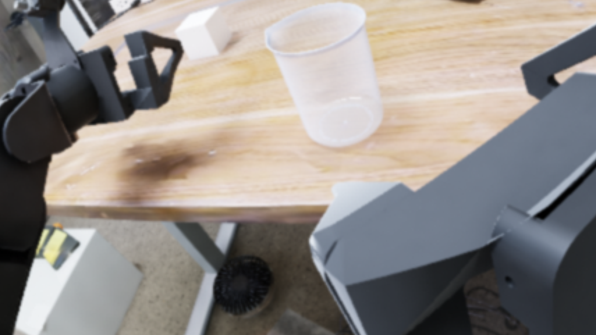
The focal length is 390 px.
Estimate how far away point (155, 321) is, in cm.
127.8
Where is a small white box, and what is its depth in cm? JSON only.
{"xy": [206, 38], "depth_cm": 51.3}
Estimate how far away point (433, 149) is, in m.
0.277
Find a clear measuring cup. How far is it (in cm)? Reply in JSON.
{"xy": [323, 36], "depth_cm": 31.6}
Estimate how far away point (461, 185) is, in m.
0.058
